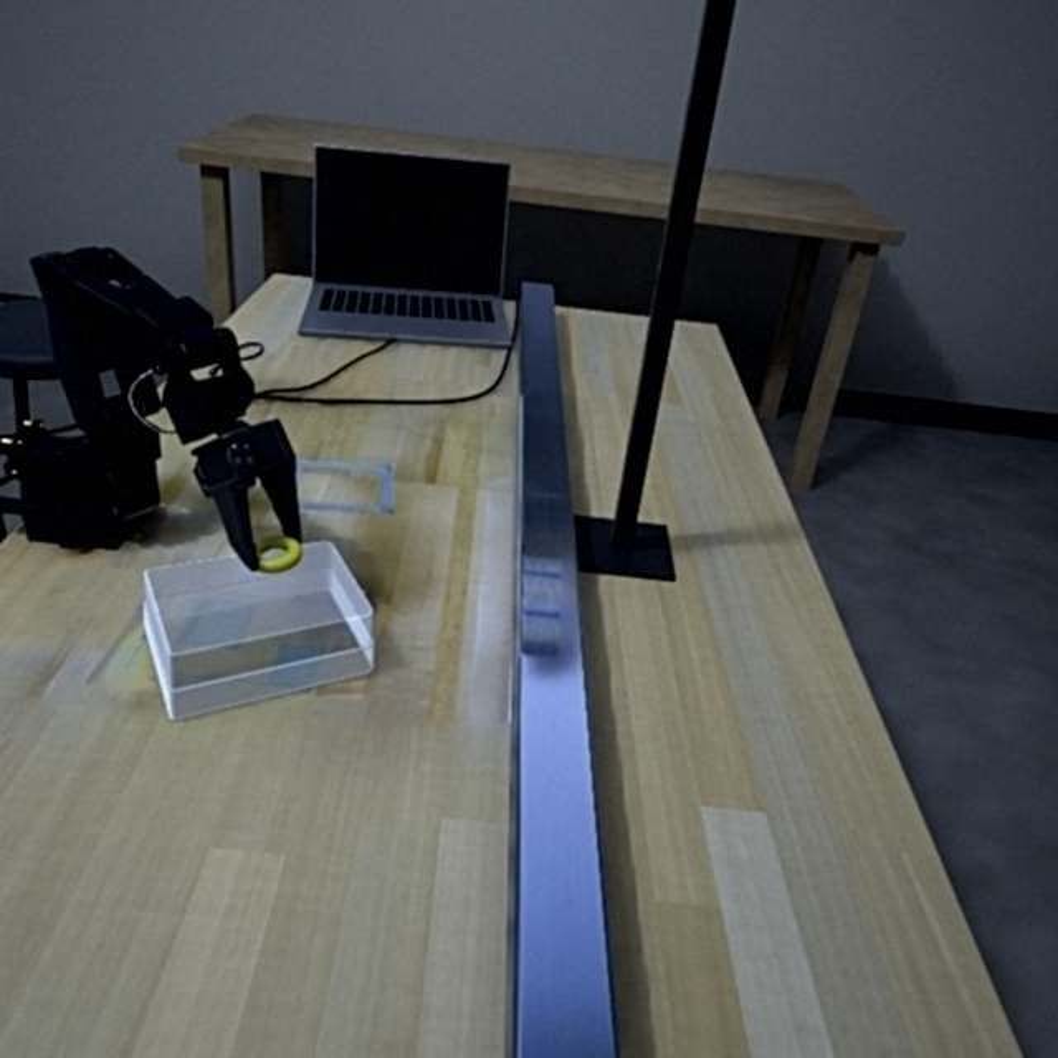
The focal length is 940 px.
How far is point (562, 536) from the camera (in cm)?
82.2
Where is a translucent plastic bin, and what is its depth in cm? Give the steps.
Pixel: (278, 625)
Edge pixels: (150, 647), (363, 595)
Size in the image = √((363 − 150)² + (647 − 595)²) = 219 px
Physical size ≈ 15.6 cm
Distance from the camera = focal length × physical size ÷ size in the image = 940 × 15.6 ÷ 219 = 67.0 cm
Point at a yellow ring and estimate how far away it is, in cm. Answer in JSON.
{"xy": [288, 562], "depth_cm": 69.0}
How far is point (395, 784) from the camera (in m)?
0.622
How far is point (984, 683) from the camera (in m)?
2.126
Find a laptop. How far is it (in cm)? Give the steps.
Pixel: (430, 258)
Edge pixels: (312, 240), (505, 253)
Size in the image = √((505 − 312)² + (253 − 240)²) = 193 px
Physical size ≈ 30.5 cm
Distance from the camera = focal length × physical size ÷ size in the image = 940 × 30.5 ÷ 193 = 148.5 cm
